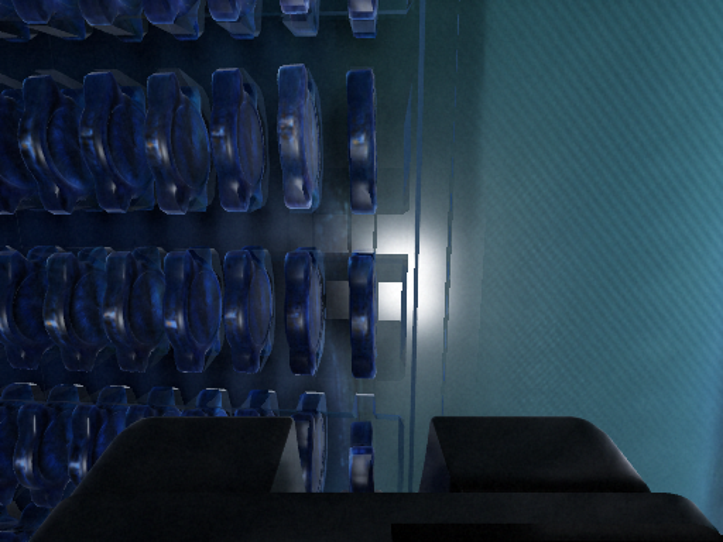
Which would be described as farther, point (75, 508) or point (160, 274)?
point (160, 274)

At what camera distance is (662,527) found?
34 mm

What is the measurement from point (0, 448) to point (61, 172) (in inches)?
4.49

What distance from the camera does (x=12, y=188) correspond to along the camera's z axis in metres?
0.143

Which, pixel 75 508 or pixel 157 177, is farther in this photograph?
pixel 157 177

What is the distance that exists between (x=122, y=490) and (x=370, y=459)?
0.357ft

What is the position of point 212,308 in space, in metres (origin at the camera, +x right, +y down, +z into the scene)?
(-0.058, 0.015, 0.161)

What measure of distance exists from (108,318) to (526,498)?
0.473 feet

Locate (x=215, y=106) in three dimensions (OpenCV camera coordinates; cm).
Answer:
(-4.5, -5.1, 12.8)

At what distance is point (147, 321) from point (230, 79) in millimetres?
91

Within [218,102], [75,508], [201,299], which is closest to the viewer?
[75,508]

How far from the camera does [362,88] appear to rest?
126 millimetres

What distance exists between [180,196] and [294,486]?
0.114m

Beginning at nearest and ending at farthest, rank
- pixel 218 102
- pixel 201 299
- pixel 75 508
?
1. pixel 75 508
2. pixel 218 102
3. pixel 201 299

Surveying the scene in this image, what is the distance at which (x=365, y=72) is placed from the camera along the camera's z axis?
12.6 cm

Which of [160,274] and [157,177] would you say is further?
[160,274]

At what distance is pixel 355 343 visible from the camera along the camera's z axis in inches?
5.41

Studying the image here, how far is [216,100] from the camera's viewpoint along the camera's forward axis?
129 millimetres

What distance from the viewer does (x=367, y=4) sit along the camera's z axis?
122 mm

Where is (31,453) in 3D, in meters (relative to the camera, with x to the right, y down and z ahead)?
(-0.123, 0.068, 0.154)

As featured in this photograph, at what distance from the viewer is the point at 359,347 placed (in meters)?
0.139

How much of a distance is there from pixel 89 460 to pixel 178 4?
0.163 metres

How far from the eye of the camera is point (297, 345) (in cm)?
14.0
